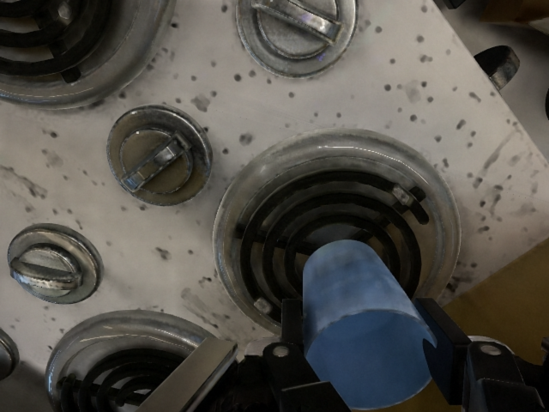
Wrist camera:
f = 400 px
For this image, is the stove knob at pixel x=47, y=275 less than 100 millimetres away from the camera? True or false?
False
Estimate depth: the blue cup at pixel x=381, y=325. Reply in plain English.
Relative to the camera, the blue cup at pixel x=381, y=325 sits at a depth of 178 millimetres.
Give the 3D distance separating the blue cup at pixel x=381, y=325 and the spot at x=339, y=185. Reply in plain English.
Between the blue cup at pixel x=381, y=325 and the spot at x=339, y=185, the distance is 70 millimetres.
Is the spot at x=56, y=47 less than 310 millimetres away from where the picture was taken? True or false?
True
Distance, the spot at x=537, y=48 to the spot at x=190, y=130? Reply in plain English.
Measured in 3D, the distance from the spot at x=537, y=48 to the spot at x=190, y=130 is 747 millimetres.
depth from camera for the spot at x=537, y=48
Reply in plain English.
In camera coordinates, the spot at x=537, y=48 has a depth of 696 millimetres.
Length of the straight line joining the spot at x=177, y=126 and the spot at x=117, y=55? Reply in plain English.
The distance separating the spot at x=177, y=126 and the spot at x=117, y=55 is roughly 40 millimetres.
